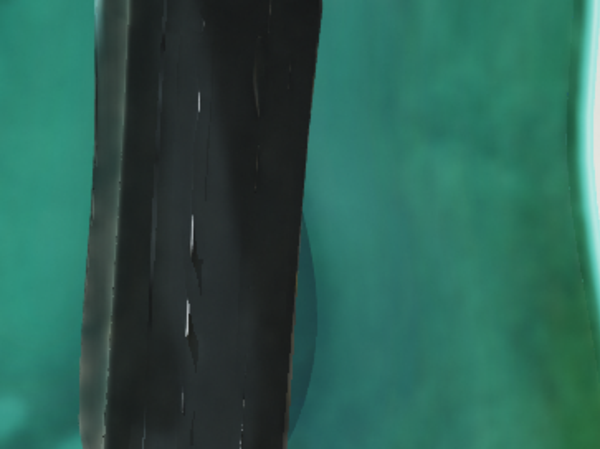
The depth of the black rounded block at (154,284) is 17.9cm.
Along the camera's viewing axis, the spot at (514,448) is 18.5cm out.
The nearer to the camera, of the spot at (20,416) and the spot at (261,2), is the spot at (261,2).
A string stretched from the spot at (448,322) to the black rounded block at (154,284) would measure 5.1cm.
